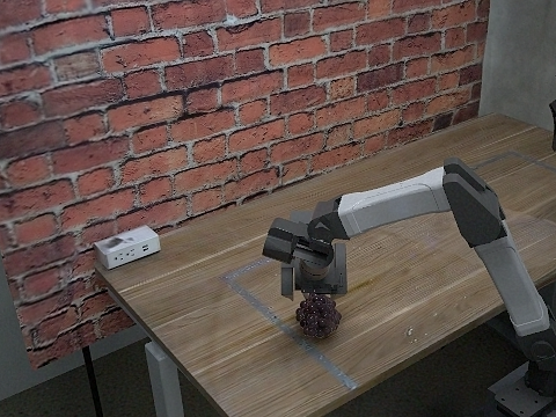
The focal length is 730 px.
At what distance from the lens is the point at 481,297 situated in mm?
1565

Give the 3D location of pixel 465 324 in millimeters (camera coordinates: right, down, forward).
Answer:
(385, 240, 1486)

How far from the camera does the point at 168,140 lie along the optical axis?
178.5 cm

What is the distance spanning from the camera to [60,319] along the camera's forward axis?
1.801 meters

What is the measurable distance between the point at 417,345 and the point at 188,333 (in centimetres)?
46.9

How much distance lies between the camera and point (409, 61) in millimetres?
2166

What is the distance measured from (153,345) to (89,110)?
0.543 metres

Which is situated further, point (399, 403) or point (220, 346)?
point (399, 403)

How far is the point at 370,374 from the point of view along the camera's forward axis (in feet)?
4.496

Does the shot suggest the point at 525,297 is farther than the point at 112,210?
No

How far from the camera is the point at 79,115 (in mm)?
1634

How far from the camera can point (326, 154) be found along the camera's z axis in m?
2.105

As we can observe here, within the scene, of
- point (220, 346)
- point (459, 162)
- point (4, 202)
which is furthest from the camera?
point (4, 202)

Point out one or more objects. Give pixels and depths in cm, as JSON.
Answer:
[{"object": "white power strip box", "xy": [122, 246], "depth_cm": 173.2}]

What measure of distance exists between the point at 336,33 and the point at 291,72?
6.83 inches

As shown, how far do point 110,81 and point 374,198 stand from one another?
0.762 meters

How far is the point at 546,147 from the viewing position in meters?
2.215

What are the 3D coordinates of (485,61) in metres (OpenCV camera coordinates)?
(0.723, -0.510, 2.509)
